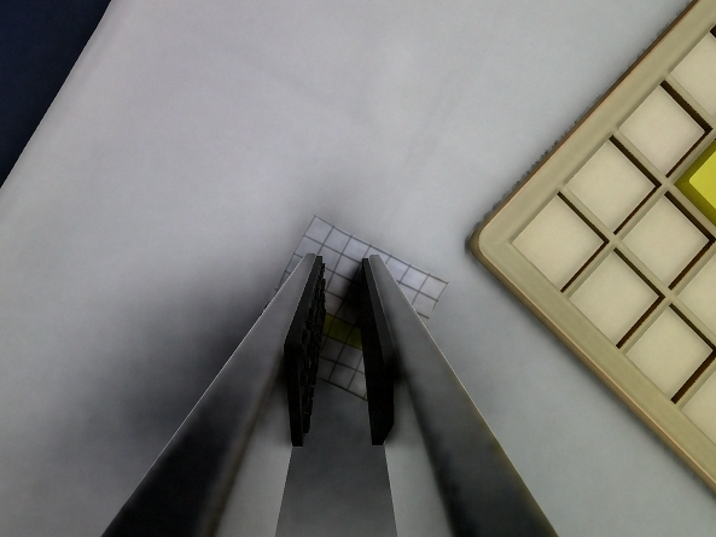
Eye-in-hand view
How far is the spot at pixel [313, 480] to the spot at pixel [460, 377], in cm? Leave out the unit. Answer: 7.0
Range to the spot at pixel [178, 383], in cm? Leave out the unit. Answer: 8.9
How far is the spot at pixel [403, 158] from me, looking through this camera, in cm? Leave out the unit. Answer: 9.8
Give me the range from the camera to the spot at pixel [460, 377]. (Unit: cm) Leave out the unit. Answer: 9.6
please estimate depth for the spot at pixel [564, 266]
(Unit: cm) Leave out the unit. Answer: 9.5
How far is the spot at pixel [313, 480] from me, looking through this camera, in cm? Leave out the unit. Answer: 9.1
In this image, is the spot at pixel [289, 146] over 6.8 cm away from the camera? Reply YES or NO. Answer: YES
